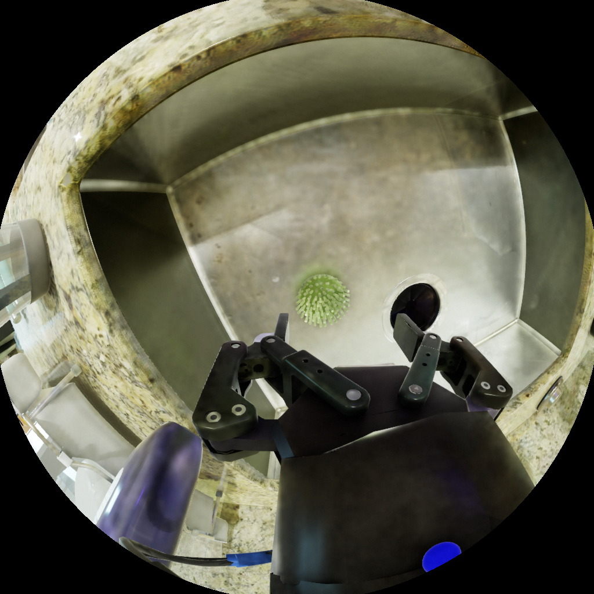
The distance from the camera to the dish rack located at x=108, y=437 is 12.2cm.
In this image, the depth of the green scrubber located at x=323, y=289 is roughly 22.9cm.
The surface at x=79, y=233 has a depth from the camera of 8.6cm.
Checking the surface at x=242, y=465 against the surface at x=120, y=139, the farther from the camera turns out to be the surface at x=242, y=465.
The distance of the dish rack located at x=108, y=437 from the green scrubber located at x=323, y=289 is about 30.0cm.
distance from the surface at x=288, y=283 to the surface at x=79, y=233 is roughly 22.2cm
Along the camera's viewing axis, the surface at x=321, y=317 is 24.4cm out.
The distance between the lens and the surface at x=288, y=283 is 25.3cm.
